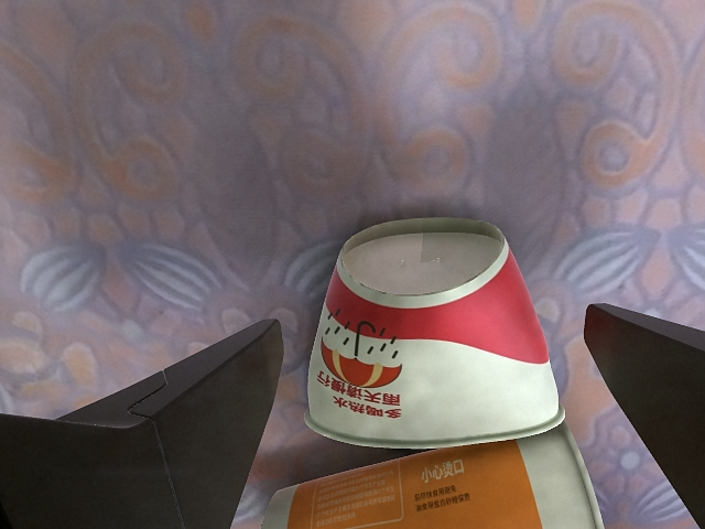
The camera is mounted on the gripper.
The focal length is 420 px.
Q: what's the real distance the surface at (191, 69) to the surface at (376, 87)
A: It's about 6 cm.
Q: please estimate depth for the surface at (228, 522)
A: About 8 cm from the camera.
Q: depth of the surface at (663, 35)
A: It's roughly 13 cm from the lens.
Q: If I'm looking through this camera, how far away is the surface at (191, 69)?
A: Approximately 14 cm.
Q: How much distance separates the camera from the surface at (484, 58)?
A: Estimated at 14 cm.
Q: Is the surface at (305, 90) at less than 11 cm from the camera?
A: Nope.
